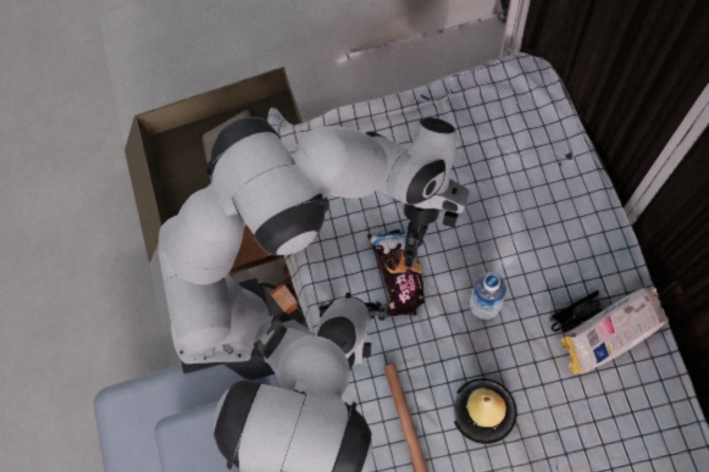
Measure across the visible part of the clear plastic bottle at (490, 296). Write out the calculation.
Physical span: about 6.4 cm
Endpoints: (472, 290), (503, 300)
Apparent span = sqrt((503 - 472)^2 + (300 - 290)^2) = 33 px
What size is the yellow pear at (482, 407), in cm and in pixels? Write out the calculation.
Physical span: about 7.2 cm
Endpoints: (467, 407), (505, 407)
Apparent span = 505 - 467 = 38 px
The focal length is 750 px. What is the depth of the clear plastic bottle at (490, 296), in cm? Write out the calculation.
Depth = focal length * physical span / apparent span = 750 * 6.4 / 33 = 145.5 cm
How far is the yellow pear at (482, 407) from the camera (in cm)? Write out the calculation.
Depth = focal length * physical span / apparent span = 750 * 7.2 / 38 = 142.1 cm
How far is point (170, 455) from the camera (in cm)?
159.3
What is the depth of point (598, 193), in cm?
166.7
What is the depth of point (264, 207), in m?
1.066
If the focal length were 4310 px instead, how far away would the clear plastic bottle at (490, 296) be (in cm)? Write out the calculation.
Depth = focal length * physical span / apparent span = 4310 * 6.4 / 33 = 835.9 cm
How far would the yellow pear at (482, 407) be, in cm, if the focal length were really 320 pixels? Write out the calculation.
Depth = focal length * physical span / apparent span = 320 * 7.2 / 38 = 60.6 cm
